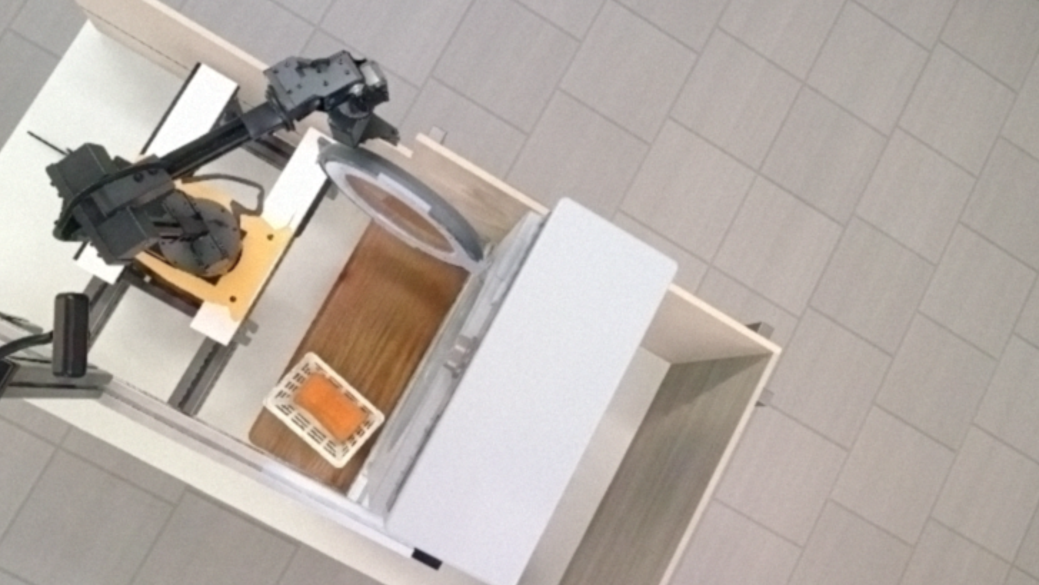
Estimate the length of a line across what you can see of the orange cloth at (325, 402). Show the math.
Physical size ≈ 10.1 cm
Opposite edges: (304, 384), (356, 430)
Size in pixels = √((356 − 304)² + (430 − 384)²) = 69 px
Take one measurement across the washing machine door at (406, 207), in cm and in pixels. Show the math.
Physical size ≈ 26.2 cm
Opposite edges: (317, 143), (487, 265)
Size in pixels = √((487 − 317)² + (265 − 143)²) = 209 px
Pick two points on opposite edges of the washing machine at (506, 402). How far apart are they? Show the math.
Physical size ≈ 37.6 cm
Opposite edges: (429, 554), (602, 217)
Size in pixels = √((602 − 429)² + (554 − 217)²) = 379 px
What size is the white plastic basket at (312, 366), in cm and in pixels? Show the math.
Physical size ≈ 14.8 cm
Opposite edges: (285, 376), (362, 444)
Size in pixels = √((362 − 285)² + (444 − 376)²) = 103 px
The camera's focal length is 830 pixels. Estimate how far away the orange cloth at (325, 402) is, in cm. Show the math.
Depth = focal length × physical size ÷ size in pixels = 830 × 10.1 ÷ 69 = 121.5 cm
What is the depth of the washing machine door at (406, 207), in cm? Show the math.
Depth = focal length × physical size ÷ size in pixels = 830 × 26.2 ÷ 209 = 104.0 cm
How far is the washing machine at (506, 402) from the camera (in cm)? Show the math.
Depth = focal length × physical size ÷ size in pixels = 830 × 37.6 ÷ 379 = 82.3 cm
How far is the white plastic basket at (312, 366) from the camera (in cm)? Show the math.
Depth = focal length × physical size ÷ size in pixels = 830 × 14.8 ÷ 103 = 119.3 cm
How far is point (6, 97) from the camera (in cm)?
200.4
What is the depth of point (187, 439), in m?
1.181
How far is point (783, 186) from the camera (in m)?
2.362
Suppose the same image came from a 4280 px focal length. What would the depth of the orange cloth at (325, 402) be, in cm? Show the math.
Depth = focal length × physical size ÷ size in pixels = 4280 × 10.1 ÷ 69 = 626.5 cm
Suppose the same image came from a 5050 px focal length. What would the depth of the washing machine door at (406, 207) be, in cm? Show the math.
Depth = focal length × physical size ÷ size in pixels = 5050 × 26.2 ÷ 209 = 633.1 cm
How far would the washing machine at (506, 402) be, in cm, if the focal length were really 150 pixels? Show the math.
Depth = focal length × physical size ÷ size in pixels = 150 × 37.6 ÷ 379 = 14.9 cm
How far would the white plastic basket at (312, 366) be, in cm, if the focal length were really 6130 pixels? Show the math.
Depth = focal length × physical size ÷ size in pixels = 6130 × 14.8 ÷ 103 = 880.8 cm
